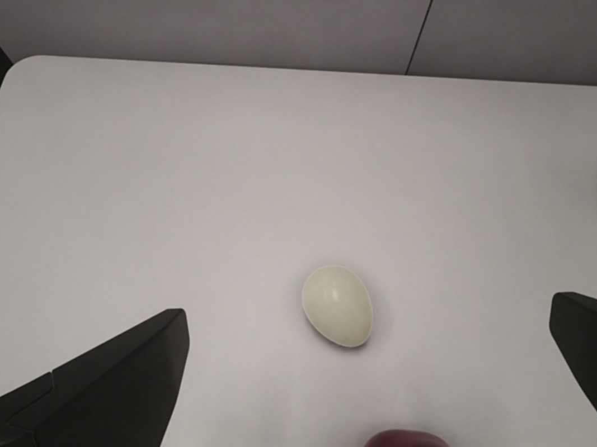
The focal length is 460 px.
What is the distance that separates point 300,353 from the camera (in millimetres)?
344

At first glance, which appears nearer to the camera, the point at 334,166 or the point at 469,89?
the point at 334,166

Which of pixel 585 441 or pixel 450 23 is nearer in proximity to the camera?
pixel 585 441

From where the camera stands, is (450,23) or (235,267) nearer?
(235,267)

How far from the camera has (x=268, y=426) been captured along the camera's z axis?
1.063 ft

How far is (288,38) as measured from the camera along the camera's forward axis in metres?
0.426

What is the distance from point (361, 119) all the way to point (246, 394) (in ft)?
0.862

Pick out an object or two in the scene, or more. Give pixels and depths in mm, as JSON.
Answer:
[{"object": "white egg", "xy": [337, 305], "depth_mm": 312}]

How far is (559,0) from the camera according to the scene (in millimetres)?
374

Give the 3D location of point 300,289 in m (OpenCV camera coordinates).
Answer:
(0.002, 0.053, 0.364)

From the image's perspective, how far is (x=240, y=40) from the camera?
16.92 inches

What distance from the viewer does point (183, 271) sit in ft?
1.210

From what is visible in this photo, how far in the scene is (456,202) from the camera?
39.8 centimetres

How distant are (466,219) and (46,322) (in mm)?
349

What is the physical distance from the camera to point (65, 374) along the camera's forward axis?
74 millimetres

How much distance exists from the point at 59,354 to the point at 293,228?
201 millimetres

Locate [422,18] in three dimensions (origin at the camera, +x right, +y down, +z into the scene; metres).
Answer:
(0.110, -0.181, 0.400)

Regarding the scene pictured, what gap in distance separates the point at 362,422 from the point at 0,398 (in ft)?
0.977
